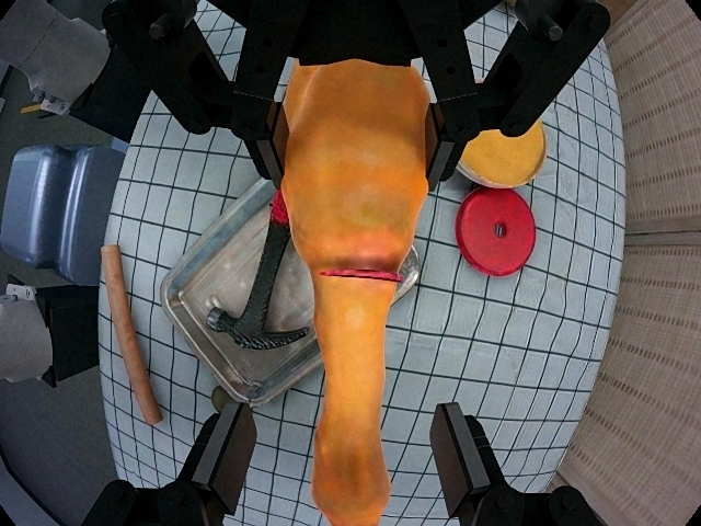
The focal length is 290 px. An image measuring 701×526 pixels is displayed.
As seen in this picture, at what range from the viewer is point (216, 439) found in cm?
7.2

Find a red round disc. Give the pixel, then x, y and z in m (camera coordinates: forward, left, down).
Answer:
[483, 205], at (0.274, -0.135, -0.058)

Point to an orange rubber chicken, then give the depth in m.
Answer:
(349, 149), 0.102 m

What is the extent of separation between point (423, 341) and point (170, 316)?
0.906 feet

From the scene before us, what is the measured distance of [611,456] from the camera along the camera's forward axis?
23.9 cm

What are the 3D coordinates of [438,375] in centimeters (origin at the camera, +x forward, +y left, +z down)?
(29.3, -9.6, 12.2)

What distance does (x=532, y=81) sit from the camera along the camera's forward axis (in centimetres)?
6.3

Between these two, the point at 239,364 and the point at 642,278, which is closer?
the point at 239,364

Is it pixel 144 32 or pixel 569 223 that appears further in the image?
pixel 569 223

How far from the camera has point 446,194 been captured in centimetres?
28.8

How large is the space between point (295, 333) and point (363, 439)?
171mm

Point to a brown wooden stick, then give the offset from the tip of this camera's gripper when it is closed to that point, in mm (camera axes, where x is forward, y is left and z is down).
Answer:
(108,260), offset (182, 295, -61)

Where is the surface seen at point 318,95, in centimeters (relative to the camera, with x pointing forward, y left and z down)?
(10.9, 1.4, -7.0)

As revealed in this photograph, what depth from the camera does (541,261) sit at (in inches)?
11.10

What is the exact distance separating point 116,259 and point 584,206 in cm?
58.9

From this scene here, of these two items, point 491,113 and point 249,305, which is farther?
point 249,305

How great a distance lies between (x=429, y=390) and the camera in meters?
0.29

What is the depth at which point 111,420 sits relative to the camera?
12.06 inches

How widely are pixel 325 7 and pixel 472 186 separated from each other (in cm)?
27.6

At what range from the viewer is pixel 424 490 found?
297 millimetres
